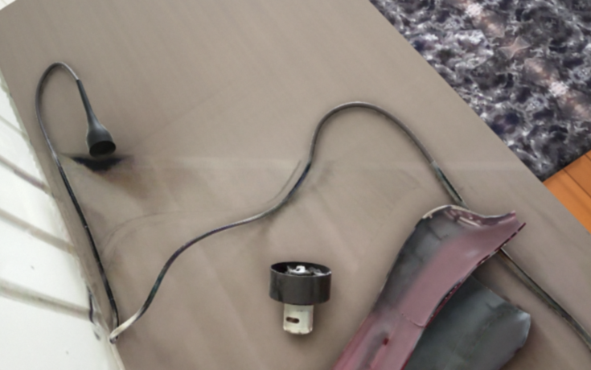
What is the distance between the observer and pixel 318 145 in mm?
566

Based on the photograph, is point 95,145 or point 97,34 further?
point 97,34

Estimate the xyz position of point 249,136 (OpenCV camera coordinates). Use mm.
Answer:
(-48, -51, 587)

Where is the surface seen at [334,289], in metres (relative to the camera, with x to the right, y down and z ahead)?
(0.035, 0.094, 0.504)

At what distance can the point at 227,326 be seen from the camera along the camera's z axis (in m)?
0.51

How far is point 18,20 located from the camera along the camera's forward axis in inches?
28.76

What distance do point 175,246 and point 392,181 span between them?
22.0cm

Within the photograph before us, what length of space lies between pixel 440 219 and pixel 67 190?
38.4cm

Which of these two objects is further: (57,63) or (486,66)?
(486,66)

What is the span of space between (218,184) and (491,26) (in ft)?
3.57

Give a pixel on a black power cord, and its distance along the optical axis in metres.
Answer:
(126, 324), 0.487 metres

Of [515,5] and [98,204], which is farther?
[515,5]

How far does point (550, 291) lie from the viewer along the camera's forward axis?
1.529ft

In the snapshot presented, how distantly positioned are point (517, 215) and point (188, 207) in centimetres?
31.1

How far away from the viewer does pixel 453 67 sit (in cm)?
138.8

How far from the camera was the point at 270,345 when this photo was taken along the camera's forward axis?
497mm

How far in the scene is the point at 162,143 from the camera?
60.7 centimetres

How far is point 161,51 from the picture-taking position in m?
0.66

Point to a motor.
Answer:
[287,288]

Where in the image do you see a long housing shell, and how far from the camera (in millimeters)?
[453, 232], 495 millimeters
